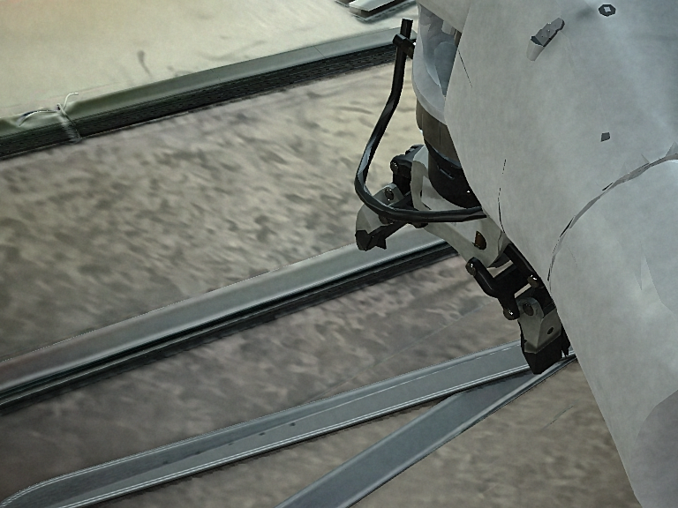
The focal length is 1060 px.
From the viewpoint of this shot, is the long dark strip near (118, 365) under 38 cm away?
No.
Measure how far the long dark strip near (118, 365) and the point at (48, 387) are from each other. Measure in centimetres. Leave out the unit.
6.0
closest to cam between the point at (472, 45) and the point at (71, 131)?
point at (472, 45)
